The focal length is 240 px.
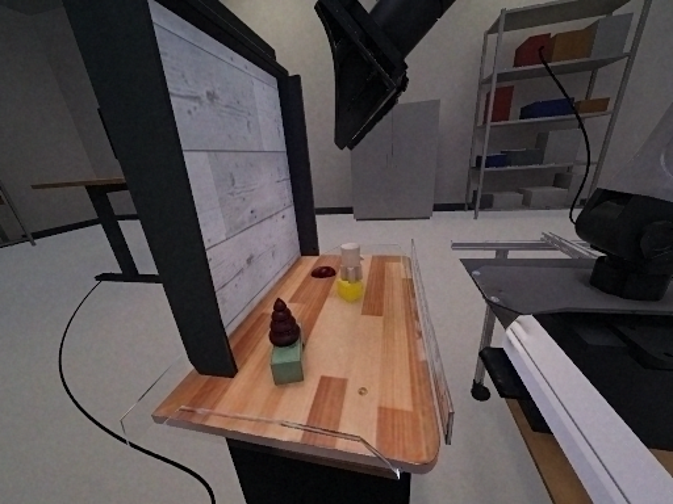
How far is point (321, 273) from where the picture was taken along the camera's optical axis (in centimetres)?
46.0

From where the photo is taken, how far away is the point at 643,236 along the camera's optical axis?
25.1 cm

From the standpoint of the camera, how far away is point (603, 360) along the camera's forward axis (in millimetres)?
429

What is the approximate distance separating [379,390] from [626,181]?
355 mm

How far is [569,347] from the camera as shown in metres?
0.433

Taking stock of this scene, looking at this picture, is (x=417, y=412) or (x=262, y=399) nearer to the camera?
(x=417, y=412)

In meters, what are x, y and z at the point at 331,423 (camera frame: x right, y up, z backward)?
(-0.004, -0.145, -0.207)

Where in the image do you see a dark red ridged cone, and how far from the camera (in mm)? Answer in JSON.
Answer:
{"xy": [279, 336], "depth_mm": 250}

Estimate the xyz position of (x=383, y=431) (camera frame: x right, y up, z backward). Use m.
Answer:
(0.038, -0.146, -0.199)

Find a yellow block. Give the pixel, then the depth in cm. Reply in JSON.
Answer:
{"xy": [356, 293], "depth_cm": 38.0}

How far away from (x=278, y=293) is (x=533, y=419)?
23.46 inches

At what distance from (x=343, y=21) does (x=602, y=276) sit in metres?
0.413

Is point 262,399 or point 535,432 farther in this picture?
point 535,432

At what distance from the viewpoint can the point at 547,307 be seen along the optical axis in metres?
0.288

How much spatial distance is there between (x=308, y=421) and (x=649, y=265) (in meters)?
0.383

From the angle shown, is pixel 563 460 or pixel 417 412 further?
pixel 563 460

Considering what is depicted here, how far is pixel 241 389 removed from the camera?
24.6 centimetres

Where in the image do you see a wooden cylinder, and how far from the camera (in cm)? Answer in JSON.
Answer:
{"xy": [351, 261], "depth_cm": 36.2}

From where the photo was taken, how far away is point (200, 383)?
25.5 cm

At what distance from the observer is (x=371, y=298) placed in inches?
15.06
